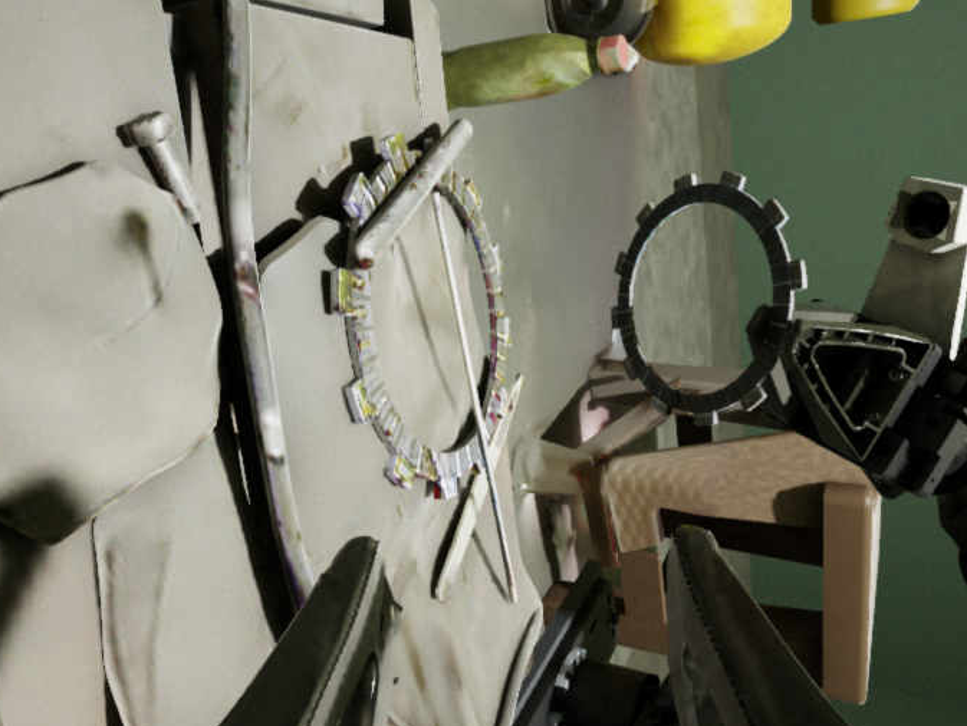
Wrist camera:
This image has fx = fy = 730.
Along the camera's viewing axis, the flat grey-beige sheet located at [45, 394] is 14 centimeters out.
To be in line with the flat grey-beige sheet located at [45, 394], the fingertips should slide 9 centimeters left.
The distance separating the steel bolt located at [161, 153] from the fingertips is 13 centimeters.
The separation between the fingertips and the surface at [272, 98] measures 15 centimeters.
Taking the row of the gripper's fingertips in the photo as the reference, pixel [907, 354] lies above it.
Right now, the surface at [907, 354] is 29 centimeters from the gripper tips.
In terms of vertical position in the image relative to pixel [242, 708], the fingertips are further up.
